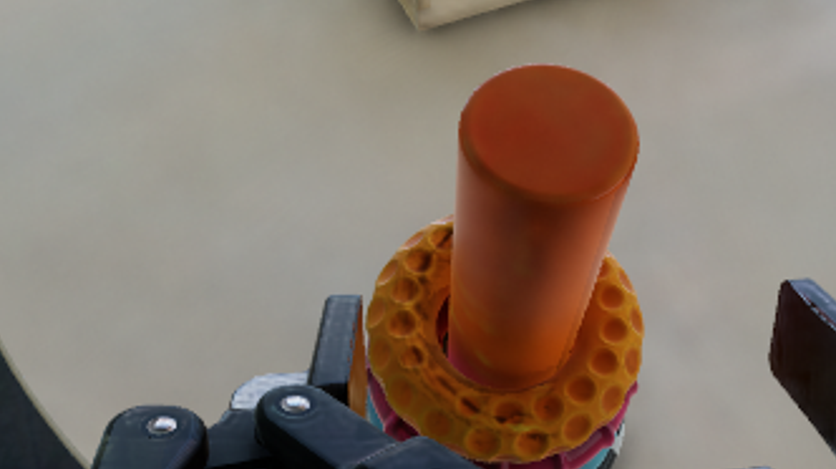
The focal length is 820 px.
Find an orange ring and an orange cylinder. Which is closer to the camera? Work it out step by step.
Orange ring: at (406, 273), depth: about 25.4 cm
Orange cylinder: at (527, 195), depth: about 16.4 cm
Comparison: 16.4 < 25.4
Closer: orange cylinder
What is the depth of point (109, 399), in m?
0.327
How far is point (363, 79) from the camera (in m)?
0.441
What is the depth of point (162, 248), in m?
0.374
